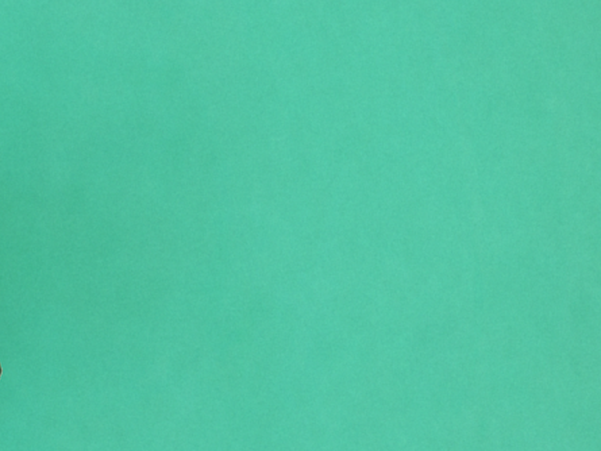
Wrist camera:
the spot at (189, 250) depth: 28.7 cm
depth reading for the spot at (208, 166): 29.2 cm
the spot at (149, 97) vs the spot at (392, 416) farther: the spot at (392, 416)
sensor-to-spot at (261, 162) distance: 30.3 cm
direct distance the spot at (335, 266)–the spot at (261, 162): 2.8 cm
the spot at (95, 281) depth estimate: 27.0 cm
